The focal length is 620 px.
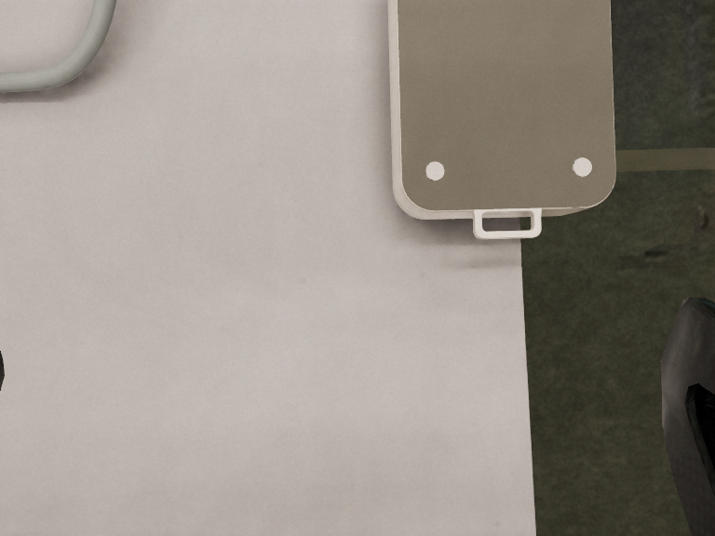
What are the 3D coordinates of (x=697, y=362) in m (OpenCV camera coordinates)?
(0.043, 0.012, 0.079)

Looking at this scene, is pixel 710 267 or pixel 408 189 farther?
pixel 710 267

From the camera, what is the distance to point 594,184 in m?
0.198

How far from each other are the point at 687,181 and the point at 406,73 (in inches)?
31.56

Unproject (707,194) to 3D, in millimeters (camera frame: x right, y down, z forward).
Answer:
(488, -102, 863)

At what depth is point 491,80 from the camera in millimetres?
199

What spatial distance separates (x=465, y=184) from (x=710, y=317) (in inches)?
4.97

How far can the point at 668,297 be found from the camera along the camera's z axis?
0.861 metres

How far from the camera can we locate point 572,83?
199 mm

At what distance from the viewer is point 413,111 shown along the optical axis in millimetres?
199

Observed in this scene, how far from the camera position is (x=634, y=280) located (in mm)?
862

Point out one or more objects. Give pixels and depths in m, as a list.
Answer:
- power strip (542, 95): 0.199 m
- grey power cord (83, 55): 0.216 m

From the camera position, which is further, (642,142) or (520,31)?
(642,142)

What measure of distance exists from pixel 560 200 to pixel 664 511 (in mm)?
829

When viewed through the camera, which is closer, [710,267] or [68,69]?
[68,69]

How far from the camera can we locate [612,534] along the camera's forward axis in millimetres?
855

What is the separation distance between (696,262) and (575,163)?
776 mm

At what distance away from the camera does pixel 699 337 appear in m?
0.079
